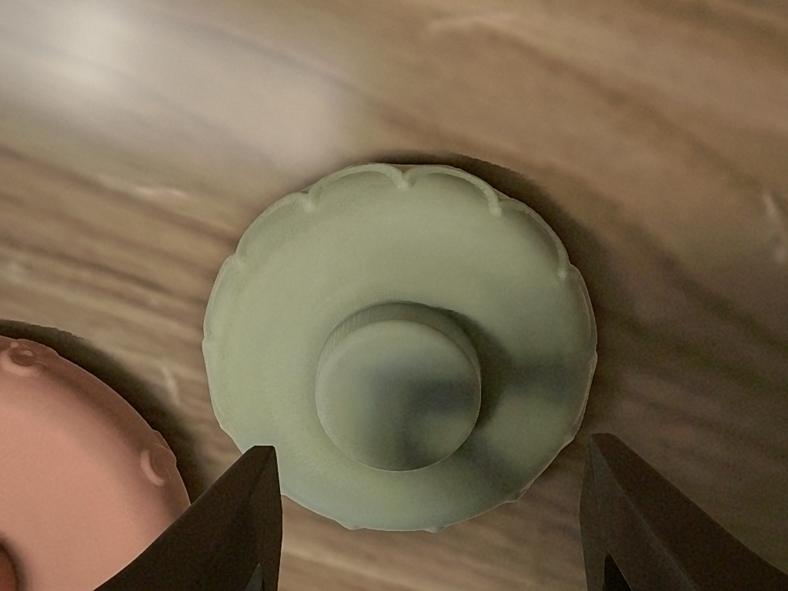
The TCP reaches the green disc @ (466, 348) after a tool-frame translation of 0.01 m right, 0.00 m up and 0.03 m forward.
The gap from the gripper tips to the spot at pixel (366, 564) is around 0.07 m.
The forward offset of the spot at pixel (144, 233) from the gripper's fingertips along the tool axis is 0.05 m.
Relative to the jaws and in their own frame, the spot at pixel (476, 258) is 0.01 m right, 0.01 m up and 0.04 m forward.
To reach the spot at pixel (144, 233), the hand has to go left.
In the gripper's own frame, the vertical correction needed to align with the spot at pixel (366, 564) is 0.06 m down.
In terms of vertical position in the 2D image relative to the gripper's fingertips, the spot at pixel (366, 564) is further down.
